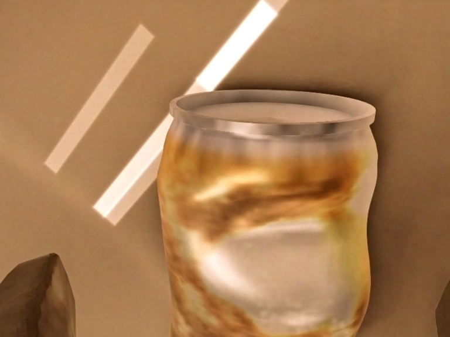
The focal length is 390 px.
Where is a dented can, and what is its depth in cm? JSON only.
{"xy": [307, 182], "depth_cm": 8.5}
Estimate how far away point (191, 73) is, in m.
0.142
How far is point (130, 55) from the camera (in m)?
0.145
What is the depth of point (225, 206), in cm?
9.1
